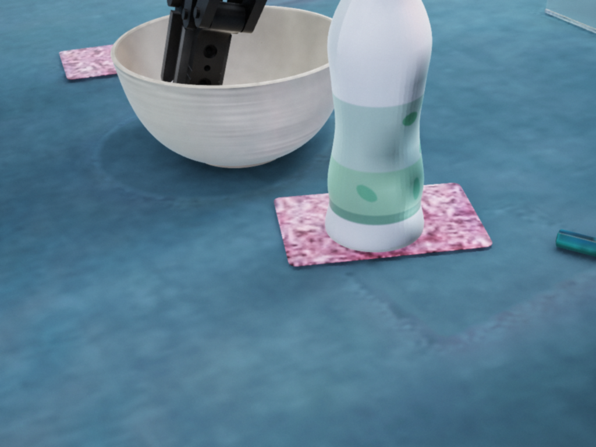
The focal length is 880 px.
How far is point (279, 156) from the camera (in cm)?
41.8
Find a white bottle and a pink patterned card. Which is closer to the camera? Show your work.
White bottle: at (369, 96), depth ≈ 32.2 cm
Pink patterned card: at (89, 57), depth ≈ 56.6 cm
Depths: 32.2 < 56.6
Closer to the camera: white bottle
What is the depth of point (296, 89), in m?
0.384
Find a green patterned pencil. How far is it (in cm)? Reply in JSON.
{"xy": [581, 242], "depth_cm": 35.1}
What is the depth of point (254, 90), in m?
0.376
